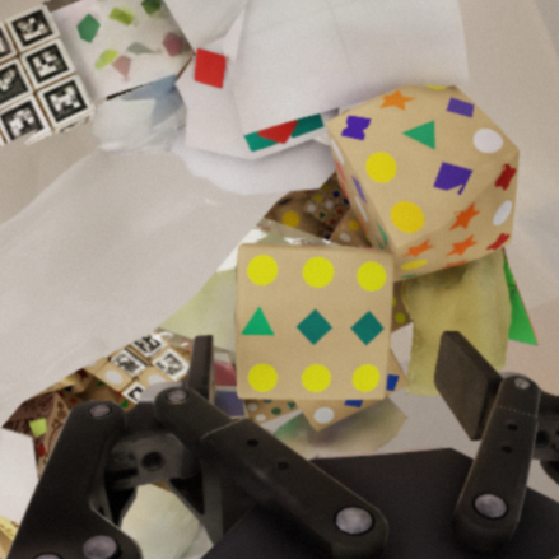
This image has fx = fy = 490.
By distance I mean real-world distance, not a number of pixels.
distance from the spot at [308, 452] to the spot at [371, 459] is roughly 161mm
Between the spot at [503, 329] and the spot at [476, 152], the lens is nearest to the spot at [476, 152].
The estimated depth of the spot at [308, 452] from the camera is 247mm.
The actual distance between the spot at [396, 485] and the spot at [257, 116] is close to 155mm.
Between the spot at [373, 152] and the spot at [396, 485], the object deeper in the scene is the spot at [373, 152].
